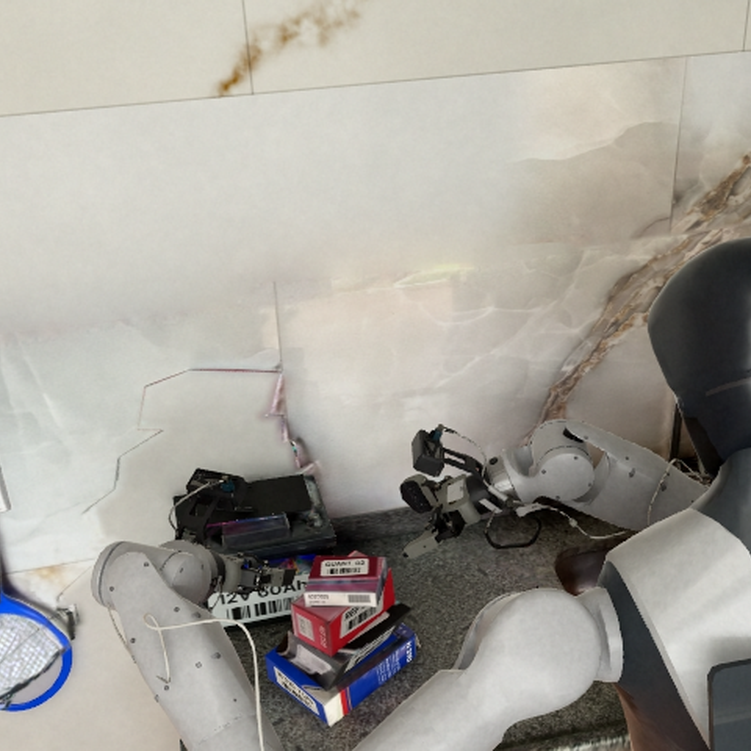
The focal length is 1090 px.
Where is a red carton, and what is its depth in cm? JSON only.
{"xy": [332, 632], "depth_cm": 147.7}
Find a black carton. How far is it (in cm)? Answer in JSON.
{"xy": [382, 626], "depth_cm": 154.9}
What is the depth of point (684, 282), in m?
1.07
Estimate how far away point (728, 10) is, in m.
1.58
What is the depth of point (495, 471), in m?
1.45
